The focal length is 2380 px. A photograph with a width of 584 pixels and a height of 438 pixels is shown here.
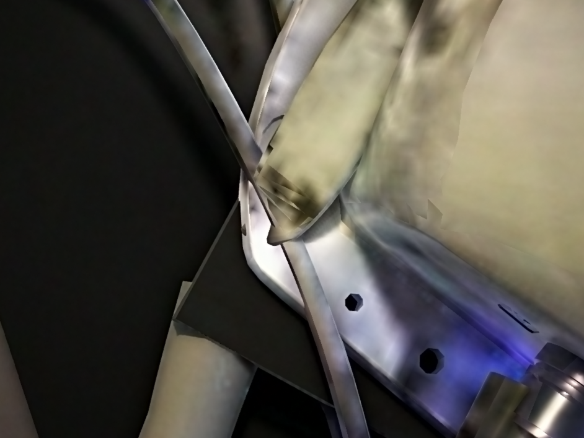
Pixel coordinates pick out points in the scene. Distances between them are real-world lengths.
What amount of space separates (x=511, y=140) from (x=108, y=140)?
0.397 ft

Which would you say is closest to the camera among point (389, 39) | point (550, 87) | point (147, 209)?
point (550, 87)

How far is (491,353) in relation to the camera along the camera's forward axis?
0.537m

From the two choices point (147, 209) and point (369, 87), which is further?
point (147, 209)

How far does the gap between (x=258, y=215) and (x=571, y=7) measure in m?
0.093

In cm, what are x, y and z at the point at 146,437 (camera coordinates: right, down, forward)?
(-3.3, 5.0, 53.9)

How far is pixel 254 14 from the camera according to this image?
56.6cm

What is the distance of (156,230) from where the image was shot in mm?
560

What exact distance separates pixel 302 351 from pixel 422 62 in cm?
7.9

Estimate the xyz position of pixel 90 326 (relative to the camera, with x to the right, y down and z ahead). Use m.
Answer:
(-0.047, 0.025, 0.556)

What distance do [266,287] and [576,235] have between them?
0.094 metres

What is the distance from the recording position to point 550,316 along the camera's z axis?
479 mm

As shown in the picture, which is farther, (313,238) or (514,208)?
(313,238)

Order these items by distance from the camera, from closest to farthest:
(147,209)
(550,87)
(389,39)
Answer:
(550,87) < (389,39) < (147,209)

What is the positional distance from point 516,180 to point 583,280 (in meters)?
0.024

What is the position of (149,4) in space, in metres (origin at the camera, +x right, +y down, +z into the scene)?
(-0.032, -0.048, 0.531)

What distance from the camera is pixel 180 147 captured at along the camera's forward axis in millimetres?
562

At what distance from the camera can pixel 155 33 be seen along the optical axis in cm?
56.3

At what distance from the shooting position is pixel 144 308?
21.97 inches

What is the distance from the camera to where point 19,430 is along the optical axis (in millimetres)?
554

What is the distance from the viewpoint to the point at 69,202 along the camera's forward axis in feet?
1.827

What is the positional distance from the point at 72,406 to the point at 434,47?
0.128 m

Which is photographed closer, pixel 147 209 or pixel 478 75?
pixel 478 75
